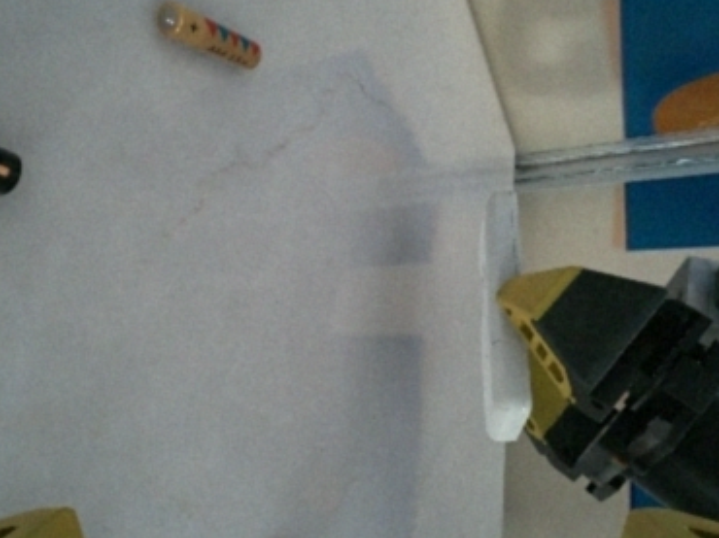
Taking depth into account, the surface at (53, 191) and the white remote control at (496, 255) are 22 cm apart.
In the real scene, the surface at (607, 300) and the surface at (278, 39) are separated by 18 cm, point to point.
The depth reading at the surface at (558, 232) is 79 cm.
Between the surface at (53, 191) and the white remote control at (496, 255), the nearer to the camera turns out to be the surface at (53, 191).
